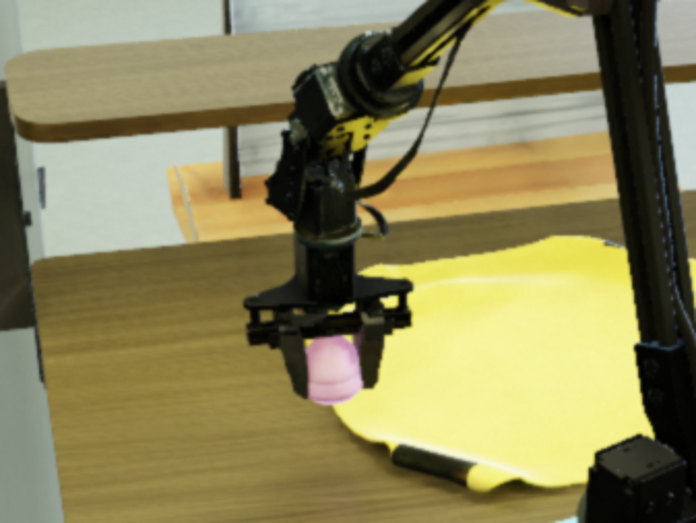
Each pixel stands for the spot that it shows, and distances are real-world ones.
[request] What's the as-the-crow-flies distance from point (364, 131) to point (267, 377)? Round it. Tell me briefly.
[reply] roughly 0.3 m
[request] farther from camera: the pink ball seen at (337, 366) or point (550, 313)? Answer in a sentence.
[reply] I think point (550, 313).
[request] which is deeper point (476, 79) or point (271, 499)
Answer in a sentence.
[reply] That would be point (476, 79).
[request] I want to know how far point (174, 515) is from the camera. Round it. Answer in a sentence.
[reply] Its depth is about 1.2 m.
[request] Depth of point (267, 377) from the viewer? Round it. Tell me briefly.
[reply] Close to 1.3 m.
